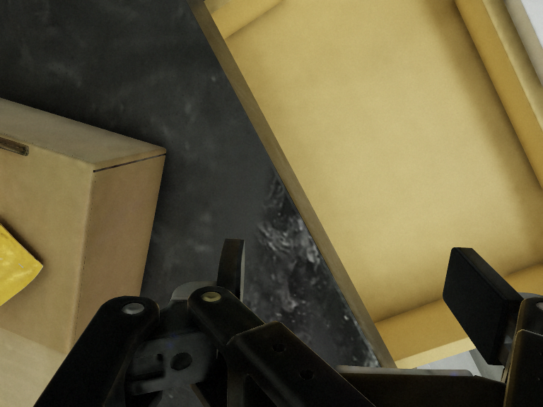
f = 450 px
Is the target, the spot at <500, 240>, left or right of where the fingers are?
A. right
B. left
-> A
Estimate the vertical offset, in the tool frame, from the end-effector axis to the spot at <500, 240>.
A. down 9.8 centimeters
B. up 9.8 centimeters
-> A
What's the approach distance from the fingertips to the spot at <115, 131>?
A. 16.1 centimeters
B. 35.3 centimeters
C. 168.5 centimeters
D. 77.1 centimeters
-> A
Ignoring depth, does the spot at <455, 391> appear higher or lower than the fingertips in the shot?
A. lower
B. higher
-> A
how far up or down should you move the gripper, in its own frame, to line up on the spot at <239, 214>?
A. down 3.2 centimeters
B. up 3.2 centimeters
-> A
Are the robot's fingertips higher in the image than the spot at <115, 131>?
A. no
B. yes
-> A
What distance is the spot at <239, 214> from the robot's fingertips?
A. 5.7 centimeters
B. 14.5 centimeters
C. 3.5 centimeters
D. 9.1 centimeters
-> B
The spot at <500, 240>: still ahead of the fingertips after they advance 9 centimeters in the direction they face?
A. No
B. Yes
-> B
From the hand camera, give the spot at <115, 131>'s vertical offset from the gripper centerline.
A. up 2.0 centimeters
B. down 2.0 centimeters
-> A
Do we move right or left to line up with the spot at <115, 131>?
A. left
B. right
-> A
